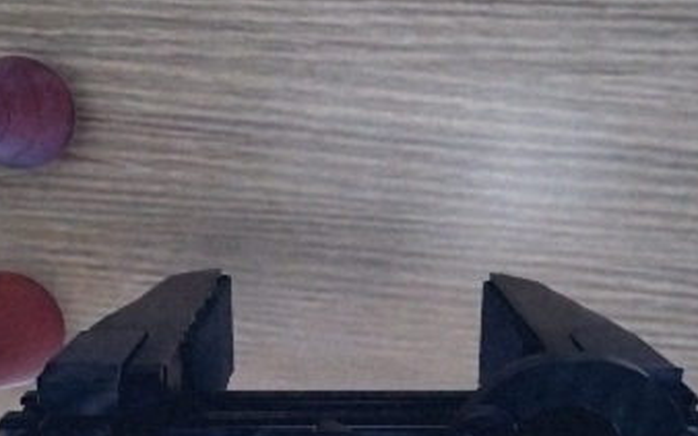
Measure how far the dark red ridged cone at <3, 100> and pixel <155, 199> are from each other. I need it in cm. Return JSON.
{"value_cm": 5.4}
How far do you reckon pixel <23, 89> is from the red cone-shaped pawn at <11, 341>, in cm? Return JSON.
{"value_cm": 7.5}
Estimate the distance from the camera to the red cone-shaped pawn at <11, 341>. I need it in cm. Return JSON.
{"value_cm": 20.2}
Distance of the dark red ridged cone at <3, 100> from the lens, in cm? Return JSON.
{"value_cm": 18.2}
Distance, pixel <230, 1> to pixel <407, 416>, in cm? Return JSON.
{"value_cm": 15.4}
